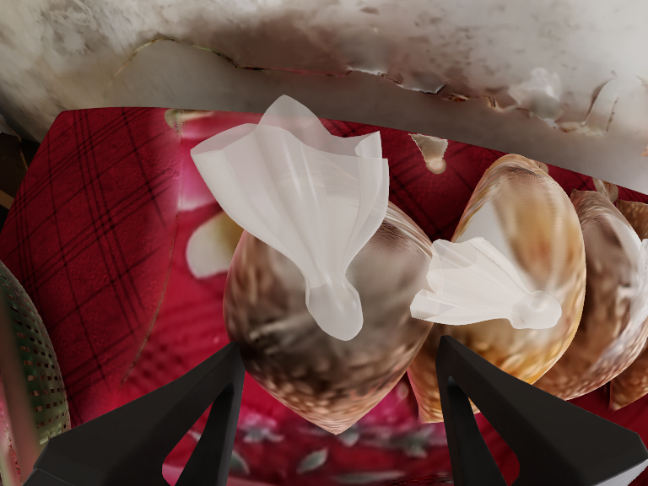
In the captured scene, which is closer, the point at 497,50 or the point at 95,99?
the point at 497,50

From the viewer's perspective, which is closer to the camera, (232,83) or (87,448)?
(87,448)

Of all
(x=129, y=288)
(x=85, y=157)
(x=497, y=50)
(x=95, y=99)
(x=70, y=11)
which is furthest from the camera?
(x=95, y=99)

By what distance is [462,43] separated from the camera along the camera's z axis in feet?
0.905

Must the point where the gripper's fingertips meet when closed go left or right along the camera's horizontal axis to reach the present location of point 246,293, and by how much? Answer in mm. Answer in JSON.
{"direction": "left", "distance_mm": 30}

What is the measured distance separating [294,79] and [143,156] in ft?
0.913

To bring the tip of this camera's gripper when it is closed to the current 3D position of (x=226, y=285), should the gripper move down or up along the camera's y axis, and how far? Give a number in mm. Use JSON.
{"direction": "up", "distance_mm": 24}

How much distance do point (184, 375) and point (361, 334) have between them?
0.051m

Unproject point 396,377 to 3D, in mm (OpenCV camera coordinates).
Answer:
(25, 46, 107)

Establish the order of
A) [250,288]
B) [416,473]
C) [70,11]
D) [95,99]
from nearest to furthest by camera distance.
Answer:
[250,288]
[416,473]
[70,11]
[95,99]

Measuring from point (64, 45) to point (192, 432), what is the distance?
0.749 metres

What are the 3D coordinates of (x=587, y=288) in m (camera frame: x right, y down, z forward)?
(0.112, 0.020, 0.111)

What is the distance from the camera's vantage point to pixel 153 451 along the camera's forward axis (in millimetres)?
54

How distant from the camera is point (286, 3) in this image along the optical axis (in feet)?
0.995

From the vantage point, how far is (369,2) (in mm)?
273

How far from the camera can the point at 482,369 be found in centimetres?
7.6

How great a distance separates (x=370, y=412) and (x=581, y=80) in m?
0.356

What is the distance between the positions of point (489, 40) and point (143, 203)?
0.336 metres

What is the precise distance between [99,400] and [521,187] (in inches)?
9.97

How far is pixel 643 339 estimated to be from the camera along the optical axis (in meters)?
0.104

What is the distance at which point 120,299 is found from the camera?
18.1cm

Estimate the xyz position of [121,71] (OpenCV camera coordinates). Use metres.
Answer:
(-0.392, -0.333, 0.507)

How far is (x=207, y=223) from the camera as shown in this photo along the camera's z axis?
0.193 m

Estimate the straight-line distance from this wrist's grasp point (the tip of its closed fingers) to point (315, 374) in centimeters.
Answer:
1.8

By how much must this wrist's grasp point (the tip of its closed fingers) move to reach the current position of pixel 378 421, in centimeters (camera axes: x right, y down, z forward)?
(2.3, 5.5, 4.6)

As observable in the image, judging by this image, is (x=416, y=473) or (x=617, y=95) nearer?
(x=416, y=473)

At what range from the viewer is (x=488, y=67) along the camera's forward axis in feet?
0.943
